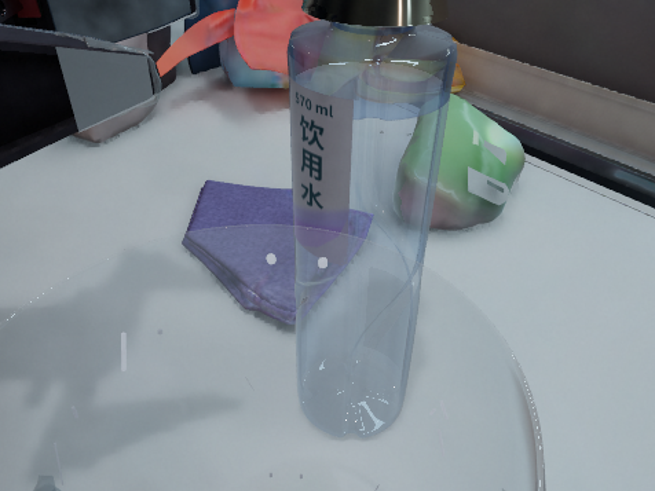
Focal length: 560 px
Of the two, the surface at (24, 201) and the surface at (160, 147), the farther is the surface at (160, 147).
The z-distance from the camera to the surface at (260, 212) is 45.4 centimeters.
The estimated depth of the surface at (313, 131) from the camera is 20.0 centimeters.
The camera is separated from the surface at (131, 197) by 49.7 centimeters.
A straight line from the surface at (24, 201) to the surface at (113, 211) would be 8.3 centimeters long.
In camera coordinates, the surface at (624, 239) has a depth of 45.5 centimeters.
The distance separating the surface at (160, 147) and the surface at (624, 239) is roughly 44.4 centimeters.
